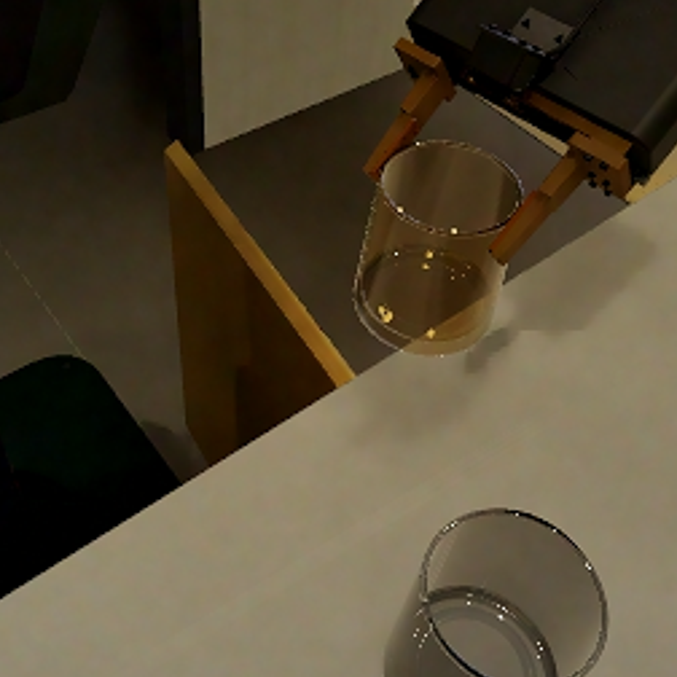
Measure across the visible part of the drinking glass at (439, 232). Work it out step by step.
Real span ≈ 11.3 cm
Edge pixels: (409, 354), (462, 142)
Span in pixels = √((462 − 409)² + (354 − 142)²) = 219 px
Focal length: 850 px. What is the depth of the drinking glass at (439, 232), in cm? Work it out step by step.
Depth = focal length × real span ÷ span in pixels = 850 × 11.3 ÷ 219 = 43.9 cm
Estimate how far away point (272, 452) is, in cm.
46.0
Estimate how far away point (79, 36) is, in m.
0.473
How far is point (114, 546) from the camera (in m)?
0.419
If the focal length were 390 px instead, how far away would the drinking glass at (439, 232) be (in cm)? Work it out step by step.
Depth = focal length × real span ÷ span in pixels = 390 × 11.3 ÷ 219 = 20.1 cm
